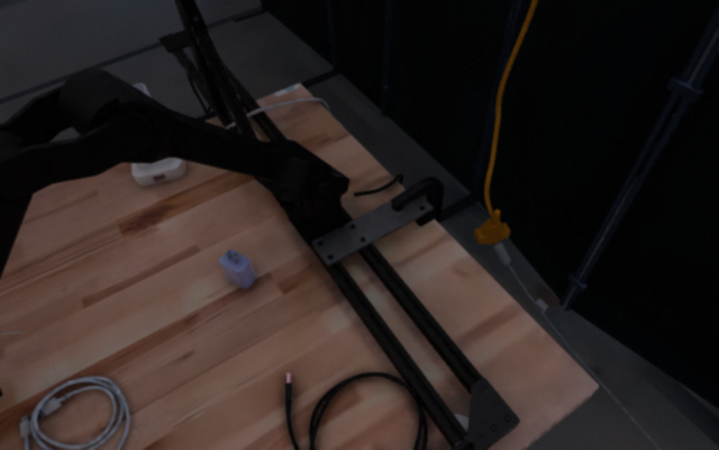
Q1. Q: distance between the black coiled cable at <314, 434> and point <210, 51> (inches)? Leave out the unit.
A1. 23.1

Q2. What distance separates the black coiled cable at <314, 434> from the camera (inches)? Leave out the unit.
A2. 21.5

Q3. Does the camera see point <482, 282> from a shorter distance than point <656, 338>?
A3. yes

